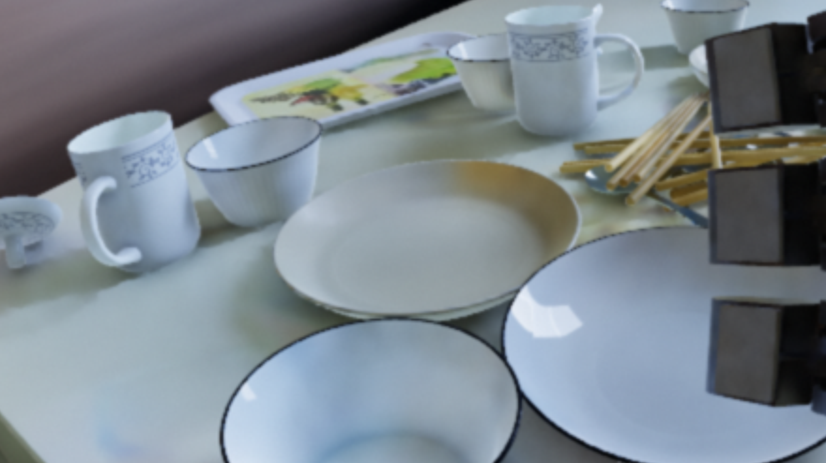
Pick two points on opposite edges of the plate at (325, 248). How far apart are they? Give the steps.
Real size ≈ 19.2 cm
Edges: (275, 239), (575, 239)
Size in the image = 575 - 275 = 300 px
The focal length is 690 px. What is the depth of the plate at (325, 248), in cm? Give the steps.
Distance from the camera = focal length * real size / size in the image = 690 * 19.2 / 300 = 44.2 cm
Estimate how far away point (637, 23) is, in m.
0.89
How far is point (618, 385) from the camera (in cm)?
29.4
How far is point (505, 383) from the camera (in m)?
0.25
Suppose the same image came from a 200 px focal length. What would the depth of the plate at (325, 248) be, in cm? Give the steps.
Distance from the camera = focal length * real size / size in the image = 200 * 19.2 / 300 = 12.8 cm
